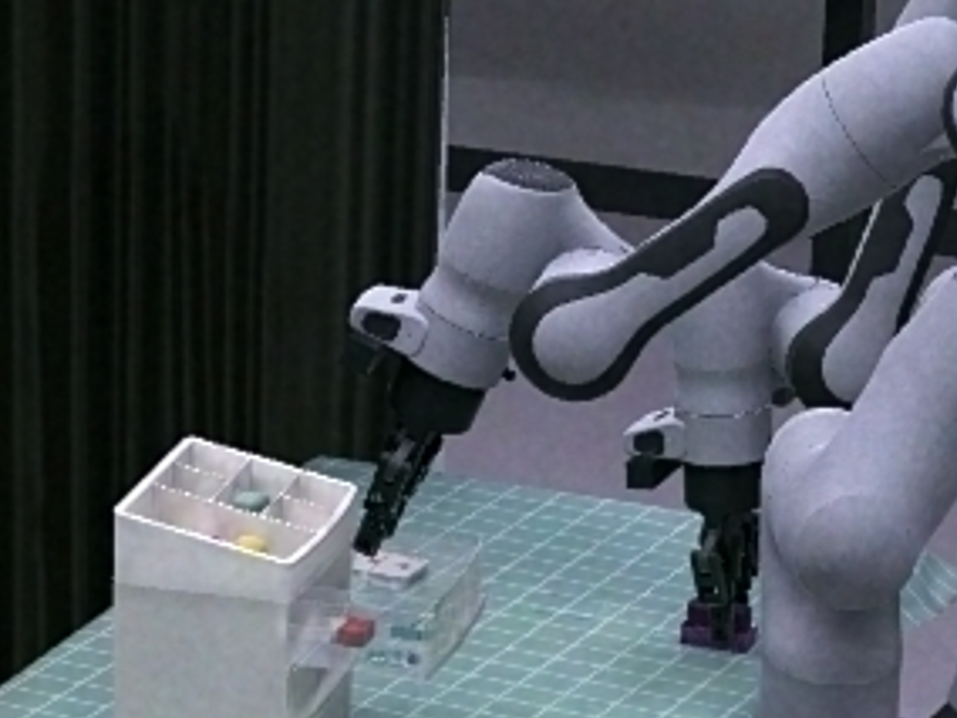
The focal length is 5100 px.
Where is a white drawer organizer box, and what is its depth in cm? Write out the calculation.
Pixel: (264, 709)
Edge pixels: (114, 614), (450, 657)
Apparent span = sqrt((450 - 114)**2 + (657 - 614)**2) = 339 px
Physical span ~ 27.9 cm
Depth = focal length * physical span / apparent span = 5100 * 27.9 / 339 = 419.7 cm
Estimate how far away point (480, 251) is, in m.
4.04
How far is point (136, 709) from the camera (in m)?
4.23
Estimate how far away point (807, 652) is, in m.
3.95
